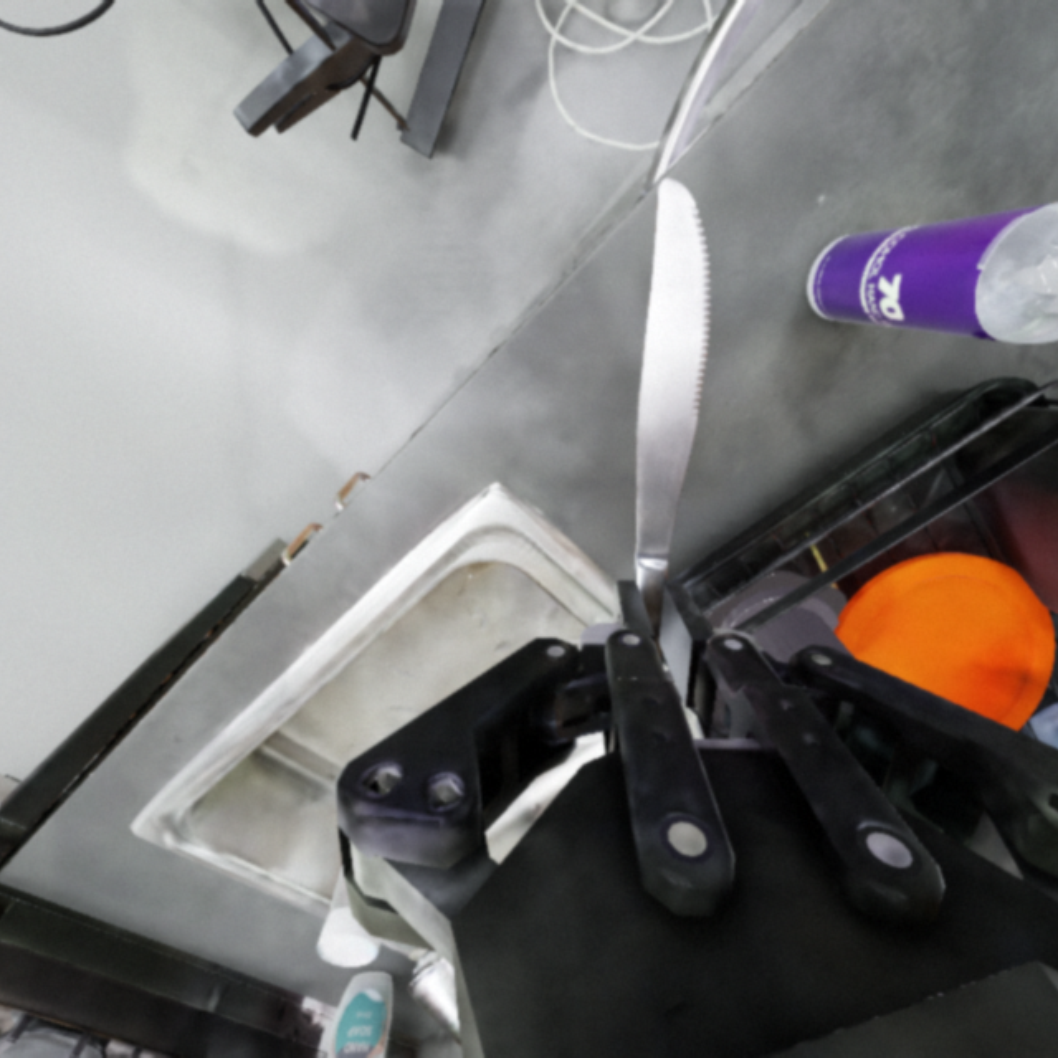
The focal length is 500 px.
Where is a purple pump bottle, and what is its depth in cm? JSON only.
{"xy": [976, 288], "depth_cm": 18.8}
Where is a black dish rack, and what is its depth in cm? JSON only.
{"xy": [1057, 433], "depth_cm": 22.5}
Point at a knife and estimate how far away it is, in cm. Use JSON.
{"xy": [673, 351], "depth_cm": 14.0}
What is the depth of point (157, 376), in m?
1.138
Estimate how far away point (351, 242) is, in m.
1.031
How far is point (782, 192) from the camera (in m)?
0.285
